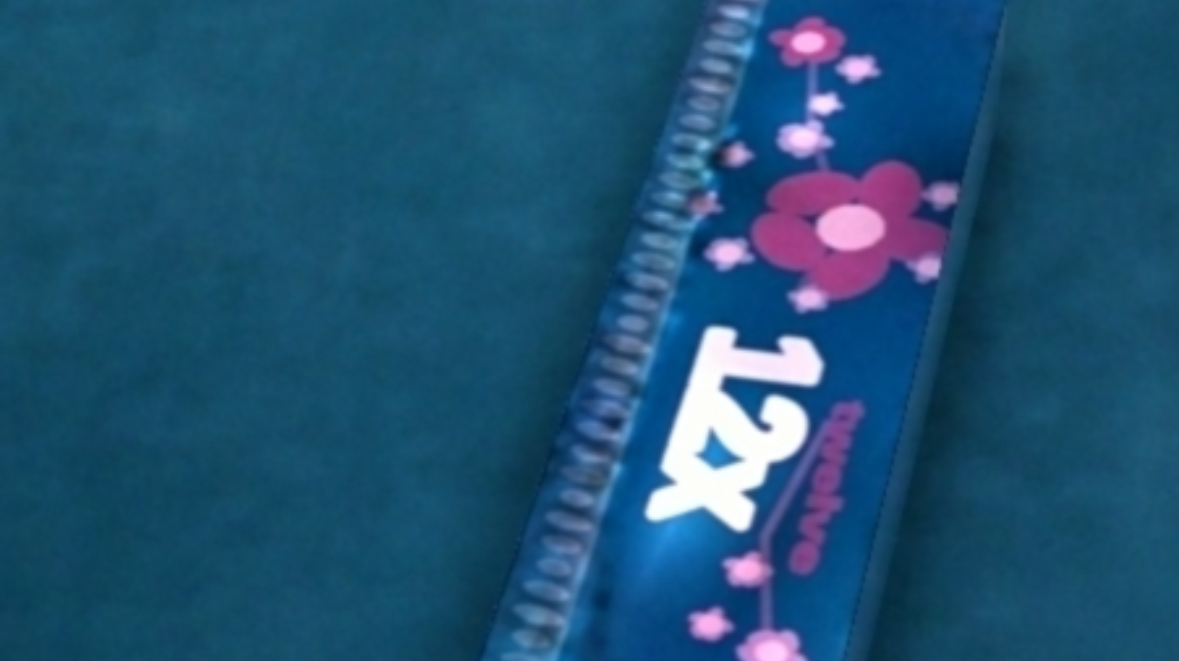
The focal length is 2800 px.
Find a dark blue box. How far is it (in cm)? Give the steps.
Location: (769, 529)
Edge pixels: (580, 363), (917, 444)
Apparent size = sqrt((917 - 580)^2 + (444 - 363)^2) = 347 px
Actual size: about 5.7 cm
Distance from the camera = focal length * actual size / apparent size = 2800 * 5.7 / 347 = 46.0 cm
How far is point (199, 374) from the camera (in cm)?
49.5
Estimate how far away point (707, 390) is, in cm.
44.7
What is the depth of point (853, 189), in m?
0.47
